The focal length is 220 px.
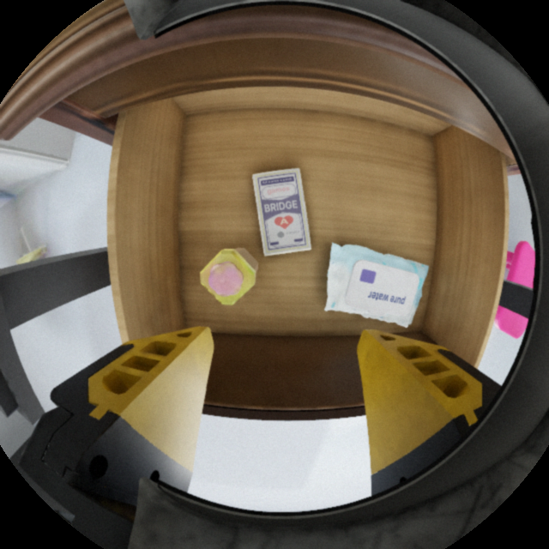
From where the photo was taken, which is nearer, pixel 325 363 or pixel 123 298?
pixel 123 298

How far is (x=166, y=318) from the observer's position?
243 millimetres

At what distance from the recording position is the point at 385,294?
0.782 ft

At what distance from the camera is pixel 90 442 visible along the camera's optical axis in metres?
0.023

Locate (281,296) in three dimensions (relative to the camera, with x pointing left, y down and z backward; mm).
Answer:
(-9, 28, -286)

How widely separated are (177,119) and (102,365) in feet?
0.943

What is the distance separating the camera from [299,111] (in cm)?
23.6

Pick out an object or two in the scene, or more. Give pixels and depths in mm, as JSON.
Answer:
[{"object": "pure water packet", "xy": [391, 286], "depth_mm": 236}]

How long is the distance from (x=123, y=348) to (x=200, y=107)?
29.7cm

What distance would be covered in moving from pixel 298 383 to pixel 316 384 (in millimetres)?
17

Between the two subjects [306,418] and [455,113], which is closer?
[455,113]

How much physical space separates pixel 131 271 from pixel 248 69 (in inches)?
7.21

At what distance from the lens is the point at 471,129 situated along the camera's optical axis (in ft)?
0.340

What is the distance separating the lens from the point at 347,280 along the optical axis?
240 millimetres

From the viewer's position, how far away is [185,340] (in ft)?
0.251

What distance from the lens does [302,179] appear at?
256mm

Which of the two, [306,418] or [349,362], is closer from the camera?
[306,418]

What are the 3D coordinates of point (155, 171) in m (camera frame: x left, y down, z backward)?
(0.126, -0.109, -0.195)
